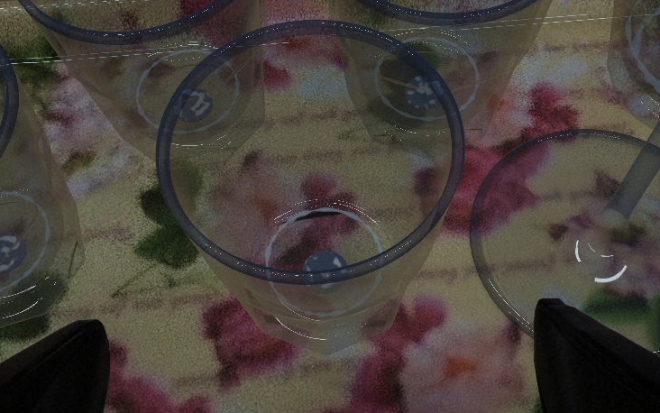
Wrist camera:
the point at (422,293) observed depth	0.215 m
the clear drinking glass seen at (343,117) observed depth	0.193 m
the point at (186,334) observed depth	0.212 m
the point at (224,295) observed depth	0.217 m
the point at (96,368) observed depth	0.139 m
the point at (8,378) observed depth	0.110 m
